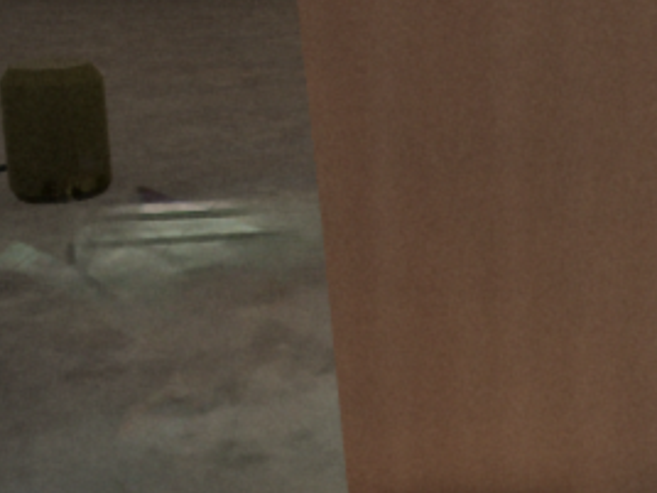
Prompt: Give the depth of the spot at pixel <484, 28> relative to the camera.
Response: around 78 mm

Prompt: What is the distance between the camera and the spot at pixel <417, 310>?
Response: around 86 mm

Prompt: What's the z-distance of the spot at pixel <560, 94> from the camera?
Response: around 79 mm

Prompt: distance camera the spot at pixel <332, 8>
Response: around 79 mm

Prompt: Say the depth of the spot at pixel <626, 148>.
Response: around 80 mm

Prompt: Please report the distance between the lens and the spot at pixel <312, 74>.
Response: around 81 mm

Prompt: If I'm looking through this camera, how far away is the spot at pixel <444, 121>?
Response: around 81 mm

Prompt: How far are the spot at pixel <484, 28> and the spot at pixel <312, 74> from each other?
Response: around 13 mm

